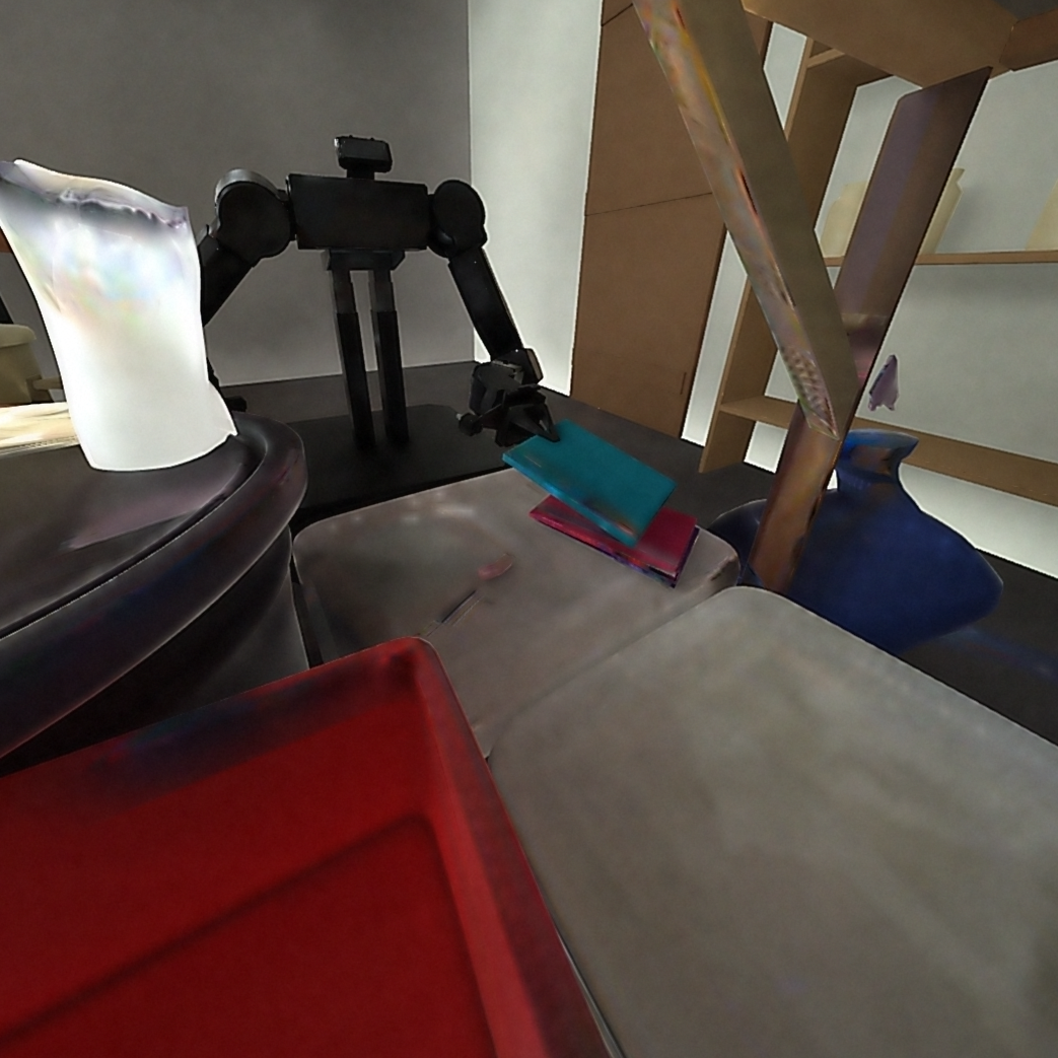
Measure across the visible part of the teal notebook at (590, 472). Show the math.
Real span ≈ 20.3 cm
Edge pixels: (535, 435), (655, 516)
Span in pixels = √((655 − 535)² + (516 − 435)²) = 145 px
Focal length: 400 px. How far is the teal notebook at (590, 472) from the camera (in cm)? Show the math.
Distance from the camera = focal length × real span / span in pixels = 400 × 20.3 / 145 = 56.0 cm
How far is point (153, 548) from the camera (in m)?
0.249
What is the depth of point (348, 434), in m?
1.216
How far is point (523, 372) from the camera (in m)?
0.866
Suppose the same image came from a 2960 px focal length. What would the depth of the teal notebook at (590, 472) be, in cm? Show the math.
Distance from the camera = focal length × real span / span in pixels = 2960 × 20.3 / 145 = 414.4 cm
